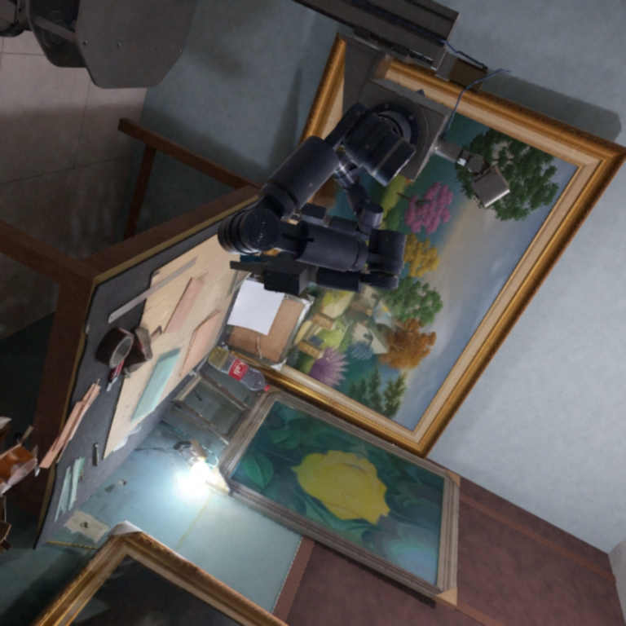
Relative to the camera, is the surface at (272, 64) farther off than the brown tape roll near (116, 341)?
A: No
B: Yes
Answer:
B
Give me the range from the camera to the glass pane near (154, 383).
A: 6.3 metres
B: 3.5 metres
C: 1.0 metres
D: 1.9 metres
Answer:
D
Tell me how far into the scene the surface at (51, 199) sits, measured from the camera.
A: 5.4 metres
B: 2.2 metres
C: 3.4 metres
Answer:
B
